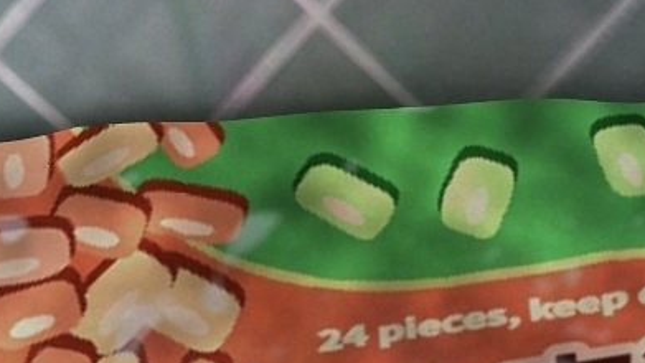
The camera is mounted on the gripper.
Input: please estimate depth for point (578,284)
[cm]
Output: Approx. 19.1 cm.
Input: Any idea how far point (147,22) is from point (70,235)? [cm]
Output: Approx. 4.3 cm.
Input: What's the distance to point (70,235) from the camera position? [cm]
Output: Approx. 19.6 cm.
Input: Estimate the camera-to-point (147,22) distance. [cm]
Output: Approx. 21.5 cm.
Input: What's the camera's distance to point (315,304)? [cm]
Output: Approx. 19.1 cm.
